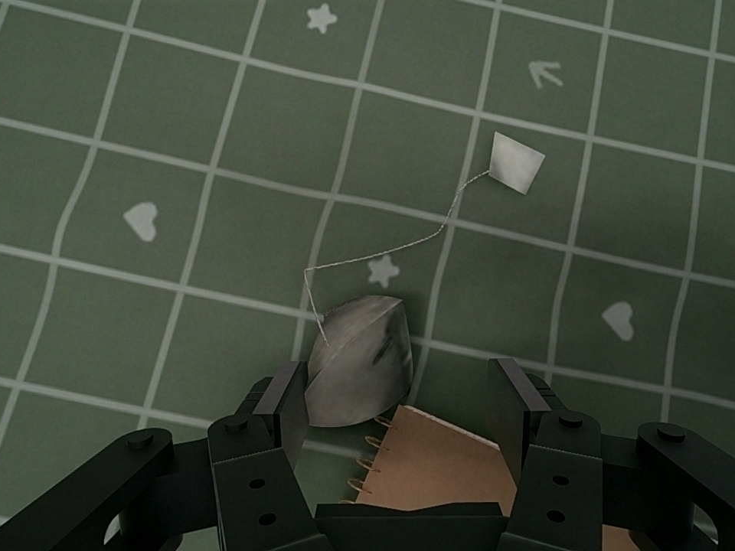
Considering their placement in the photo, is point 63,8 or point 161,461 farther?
point 63,8

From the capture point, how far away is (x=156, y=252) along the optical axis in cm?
18.4

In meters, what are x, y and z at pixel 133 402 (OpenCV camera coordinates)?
(-0.085, 0.046, 0.178)

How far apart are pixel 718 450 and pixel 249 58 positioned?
0.197 m

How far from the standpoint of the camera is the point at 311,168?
0.621 ft

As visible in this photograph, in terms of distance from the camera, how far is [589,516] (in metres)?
0.067

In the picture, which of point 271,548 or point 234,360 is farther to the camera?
point 234,360

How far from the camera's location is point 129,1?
0.195m

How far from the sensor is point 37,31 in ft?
0.633

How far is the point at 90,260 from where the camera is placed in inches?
7.21

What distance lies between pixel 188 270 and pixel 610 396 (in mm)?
169

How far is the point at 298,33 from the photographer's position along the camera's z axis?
0.642 feet

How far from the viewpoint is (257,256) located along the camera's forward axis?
0.185 m

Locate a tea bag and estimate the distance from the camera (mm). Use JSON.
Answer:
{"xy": [365, 353], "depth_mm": 153}

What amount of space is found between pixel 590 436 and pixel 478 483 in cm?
8.2

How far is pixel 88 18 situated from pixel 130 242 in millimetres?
93

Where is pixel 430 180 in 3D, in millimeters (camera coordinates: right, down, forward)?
(25, -38, 190)

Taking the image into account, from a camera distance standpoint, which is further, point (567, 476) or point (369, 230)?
point (369, 230)
